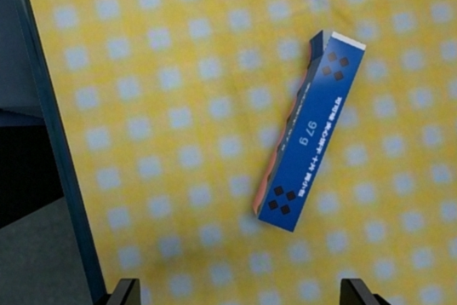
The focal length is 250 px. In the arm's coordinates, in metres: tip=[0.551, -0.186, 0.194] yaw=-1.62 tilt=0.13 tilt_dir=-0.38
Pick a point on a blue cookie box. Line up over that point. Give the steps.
Blue cookie box: pixel (334, 69)
Going straight down, the gripper lands at: (222, 173)
Error right in the image ≈ 0.133 m
Error up in the image ≈ 0.137 m
Image right, in the arm's axes = (cos(yaw), sin(yaw)) = (cos(-1.62), sin(-1.62)) = (-0.049, -0.999)
Image up, in the arm's axes = (-sin(yaw), cos(yaw)) = (0.999, -0.049)
Move = error right × image right + error up × image up = 0.133 × (-0.049, -0.999) + 0.137 × (0.999, -0.049) = (0.130, -0.140) m
Target = tip + move = (0.551, -0.186) + (0.130, -0.140) = (0.681, -0.326) m
Length of the move = √(0.130² + (-0.140)²) = 0.191 m
Lined up to begin with (within 0.02 m)? 0.191 ≥ 0.02, so no
